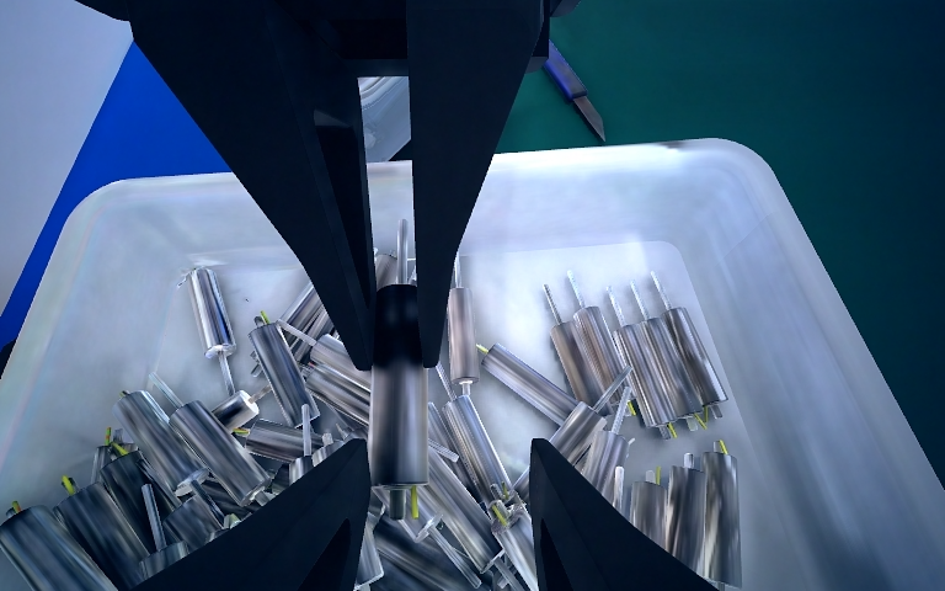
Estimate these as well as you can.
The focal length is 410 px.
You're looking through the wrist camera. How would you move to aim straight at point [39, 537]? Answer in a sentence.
Translate 5.7 in left and 2.6 in down.
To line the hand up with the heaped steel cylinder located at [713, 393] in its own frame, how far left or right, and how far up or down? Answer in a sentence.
The alignment correction needed for the heaped steel cylinder located at [713, 393] in the end effector's frame is 4.8 in right and 2.0 in down.
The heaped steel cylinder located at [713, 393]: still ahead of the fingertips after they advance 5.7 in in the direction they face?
no
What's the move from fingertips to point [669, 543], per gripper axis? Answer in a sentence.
I'd say 3.4 in right, 3.6 in down and 2.1 in forward.
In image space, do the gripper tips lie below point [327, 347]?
Yes.
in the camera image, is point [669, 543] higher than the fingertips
No.
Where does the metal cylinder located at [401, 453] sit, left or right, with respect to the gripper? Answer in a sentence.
For the metal cylinder located at [401, 453], it's left.
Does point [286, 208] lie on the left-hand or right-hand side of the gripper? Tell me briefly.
Left, I think.
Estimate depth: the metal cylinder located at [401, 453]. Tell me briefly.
Estimated at 3.7 in.
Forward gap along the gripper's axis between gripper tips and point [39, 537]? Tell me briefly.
About 1.3 in along the axis.
